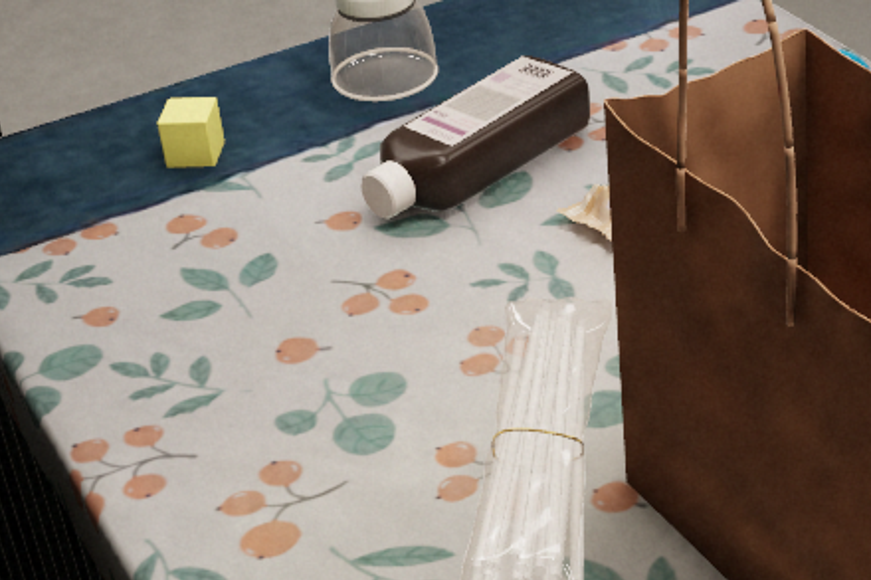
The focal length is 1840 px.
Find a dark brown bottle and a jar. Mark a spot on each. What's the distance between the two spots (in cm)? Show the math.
Dark brown bottle: pixel (539, 111), depth ≈ 116.0 cm
Jar: pixel (377, 60), depth ≈ 124.7 cm
Difference in the image plane ≈ 11.5 cm
Depth difference = 124.7 - 116.0 = 8.7 cm
Straight-line distance = sqrt(difference in the image plane^2 + depth difference^2) = sqrt(11.5^2 + 8.7^2) = 14.4 cm
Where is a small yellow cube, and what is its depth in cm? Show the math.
Position in the image: (196, 133)
Opposite edges: (188, 99), (191, 165)
Span in the image = sqrt((191 - 188)^2 + (165 - 99)^2) = 66 px
Actual span ≈ 4.5 cm
Depth = focal length * actual span / span in the image = 1840 * 4.5 / 66 = 125.5 cm
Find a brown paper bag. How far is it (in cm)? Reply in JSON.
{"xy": [784, 361], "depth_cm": 72.3}
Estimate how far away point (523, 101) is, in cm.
115.9
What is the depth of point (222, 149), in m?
1.238
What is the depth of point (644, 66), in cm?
127.0
